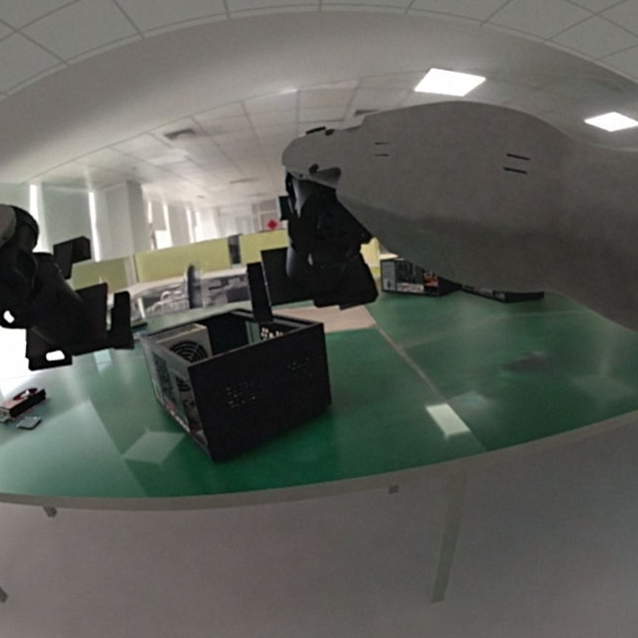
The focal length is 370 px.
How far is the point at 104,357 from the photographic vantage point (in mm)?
1296

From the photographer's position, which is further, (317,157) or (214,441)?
(214,441)

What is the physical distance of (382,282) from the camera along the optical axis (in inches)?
73.56

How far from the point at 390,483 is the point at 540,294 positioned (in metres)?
1.42

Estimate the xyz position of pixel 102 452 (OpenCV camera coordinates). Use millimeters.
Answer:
(-441, 254, 610)

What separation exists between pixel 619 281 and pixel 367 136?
0.513 feet

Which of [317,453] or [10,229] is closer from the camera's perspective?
[10,229]

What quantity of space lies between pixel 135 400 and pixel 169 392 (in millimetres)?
265

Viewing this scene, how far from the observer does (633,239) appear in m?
0.12

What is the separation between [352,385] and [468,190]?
688 mm

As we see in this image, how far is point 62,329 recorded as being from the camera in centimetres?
28.8

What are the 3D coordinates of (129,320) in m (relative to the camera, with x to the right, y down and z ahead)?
(-0.201, -0.003, 0.352)

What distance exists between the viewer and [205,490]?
491mm

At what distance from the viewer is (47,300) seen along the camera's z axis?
0.26m

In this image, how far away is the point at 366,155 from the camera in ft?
0.64

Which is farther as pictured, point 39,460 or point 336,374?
point 336,374

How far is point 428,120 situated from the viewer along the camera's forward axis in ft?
0.59
